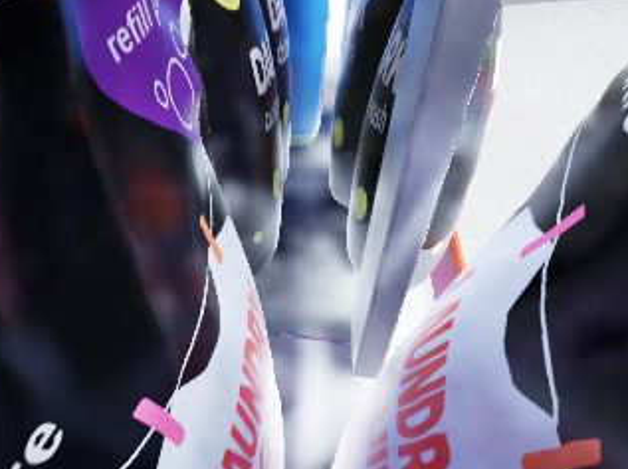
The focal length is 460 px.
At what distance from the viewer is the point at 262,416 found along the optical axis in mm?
129

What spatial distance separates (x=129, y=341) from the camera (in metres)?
0.08

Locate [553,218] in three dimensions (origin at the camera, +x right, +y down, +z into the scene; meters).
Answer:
(0.044, -0.003, 0.121)

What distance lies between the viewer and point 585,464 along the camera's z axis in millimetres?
83

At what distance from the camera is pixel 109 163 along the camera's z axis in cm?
8.1

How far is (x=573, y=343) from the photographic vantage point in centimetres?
9.8

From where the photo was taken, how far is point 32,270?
0.06 metres

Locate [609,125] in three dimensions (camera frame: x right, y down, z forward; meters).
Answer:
(0.052, -0.021, 0.120)

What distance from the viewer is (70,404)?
0.203 feet

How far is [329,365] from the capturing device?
0.28 m

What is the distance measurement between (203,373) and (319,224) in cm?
27.4

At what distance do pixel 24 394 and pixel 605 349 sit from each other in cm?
9.0

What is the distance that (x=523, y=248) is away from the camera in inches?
4.91

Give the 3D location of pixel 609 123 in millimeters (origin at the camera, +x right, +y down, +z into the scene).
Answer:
(53, -22, 120)
